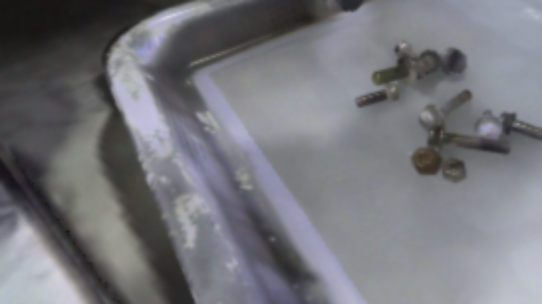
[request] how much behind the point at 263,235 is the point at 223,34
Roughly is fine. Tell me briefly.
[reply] 8 cm farther.
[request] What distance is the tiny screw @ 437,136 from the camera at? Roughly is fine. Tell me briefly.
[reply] 17 cm.
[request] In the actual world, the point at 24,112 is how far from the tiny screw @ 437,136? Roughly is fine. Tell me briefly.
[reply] About 17 cm apart.
